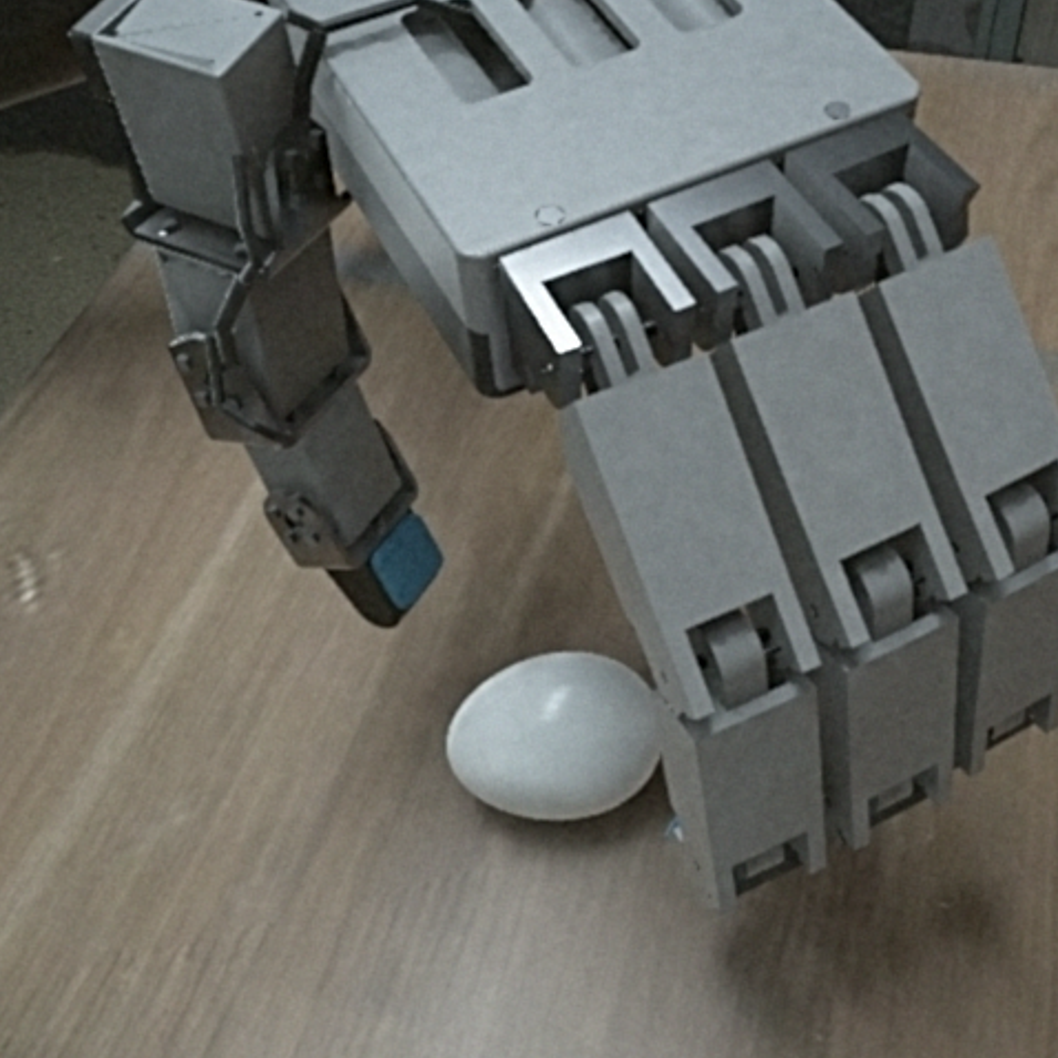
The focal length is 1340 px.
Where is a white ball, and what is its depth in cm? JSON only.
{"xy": [558, 716], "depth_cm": 35.5}
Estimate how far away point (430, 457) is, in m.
0.482
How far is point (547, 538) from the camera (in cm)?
45.6
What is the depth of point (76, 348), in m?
0.523
